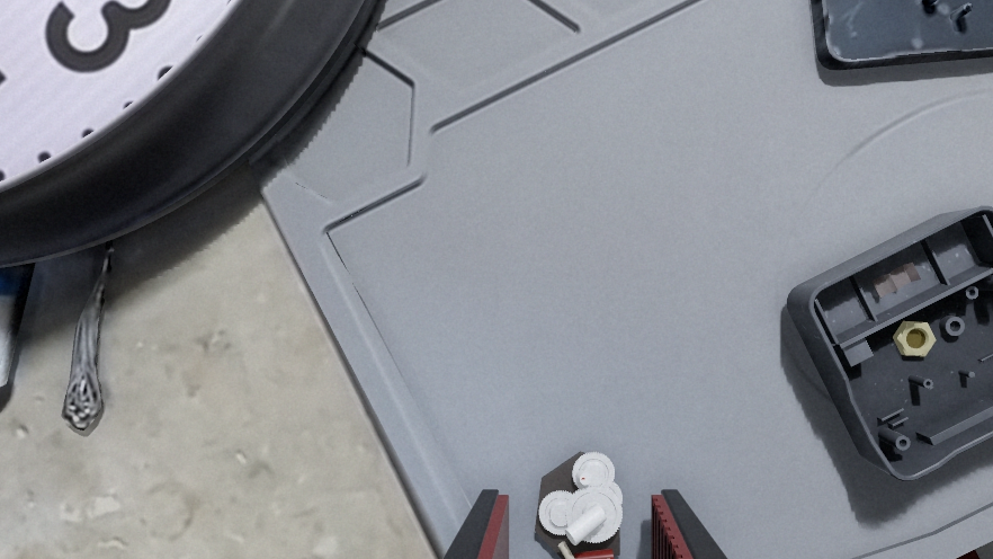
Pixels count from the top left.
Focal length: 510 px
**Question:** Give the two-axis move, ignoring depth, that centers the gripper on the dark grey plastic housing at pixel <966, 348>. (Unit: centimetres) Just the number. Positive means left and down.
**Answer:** -11, -5

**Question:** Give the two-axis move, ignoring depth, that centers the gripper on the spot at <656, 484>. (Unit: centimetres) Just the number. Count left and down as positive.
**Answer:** -2, -1

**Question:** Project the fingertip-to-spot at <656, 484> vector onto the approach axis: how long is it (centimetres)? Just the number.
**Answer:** 1

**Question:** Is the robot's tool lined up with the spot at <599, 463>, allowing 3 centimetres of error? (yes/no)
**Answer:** yes

